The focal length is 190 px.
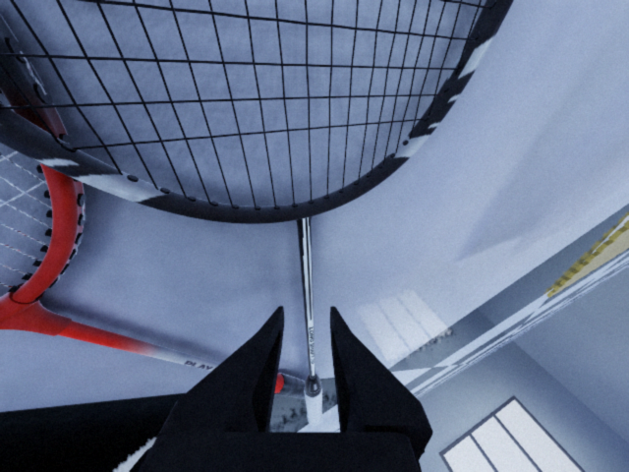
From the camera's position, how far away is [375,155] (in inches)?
4.46

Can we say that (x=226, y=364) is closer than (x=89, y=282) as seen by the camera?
Yes

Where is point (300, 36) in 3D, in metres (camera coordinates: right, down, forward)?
(-0.005, -0.073, 0.071)

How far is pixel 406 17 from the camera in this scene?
79 millimetres

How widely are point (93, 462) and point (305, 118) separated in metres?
0.42

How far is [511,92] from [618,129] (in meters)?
0.22

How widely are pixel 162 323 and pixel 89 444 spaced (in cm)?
20.2

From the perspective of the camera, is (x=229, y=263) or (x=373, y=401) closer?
(x=373, y=401)

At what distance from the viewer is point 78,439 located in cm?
17.7

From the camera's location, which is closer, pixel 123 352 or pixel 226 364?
pixel 226 364

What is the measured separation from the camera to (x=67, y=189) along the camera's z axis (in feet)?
0.21

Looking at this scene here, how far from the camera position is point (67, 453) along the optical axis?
186 mm

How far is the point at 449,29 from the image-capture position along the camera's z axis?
8.8 cm

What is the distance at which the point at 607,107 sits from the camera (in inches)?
6.85

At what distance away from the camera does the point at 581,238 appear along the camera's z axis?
482 millimetres

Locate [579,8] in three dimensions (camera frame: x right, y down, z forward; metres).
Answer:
(0.145, -0.125, 0.105)

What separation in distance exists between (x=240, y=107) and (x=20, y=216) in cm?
9.2
